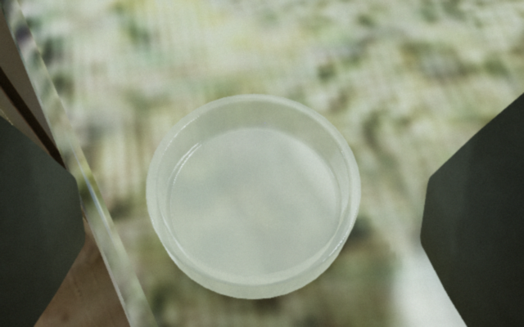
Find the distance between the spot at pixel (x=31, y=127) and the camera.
I'd say 318 mm.

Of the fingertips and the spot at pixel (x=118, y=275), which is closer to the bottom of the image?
The spot at pixel (x=118, y=275) is closer to the bottom edge than the fingertips.

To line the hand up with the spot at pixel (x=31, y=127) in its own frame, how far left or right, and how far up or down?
Move the gripper 140 mm left and 68 mm down.

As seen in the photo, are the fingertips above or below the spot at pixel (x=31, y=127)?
The fingertips appear below the spot at pixel (x=31, y=127) in the photo.

